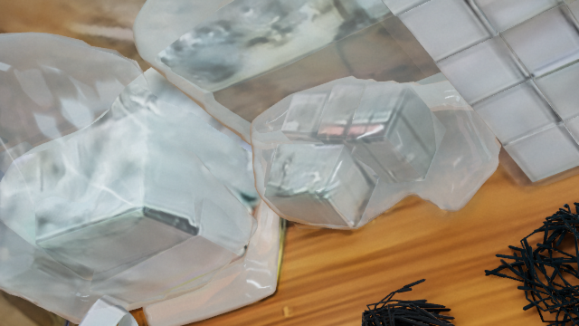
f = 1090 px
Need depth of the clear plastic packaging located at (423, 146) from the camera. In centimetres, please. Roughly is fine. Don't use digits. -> Seventy-one centimetres
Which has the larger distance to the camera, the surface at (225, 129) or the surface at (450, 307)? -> The surface at (225, 129)
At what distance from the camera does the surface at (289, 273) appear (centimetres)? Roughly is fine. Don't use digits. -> Seventy-eight centimetres
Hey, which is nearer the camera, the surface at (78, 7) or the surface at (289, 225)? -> The surface at (289, 225)
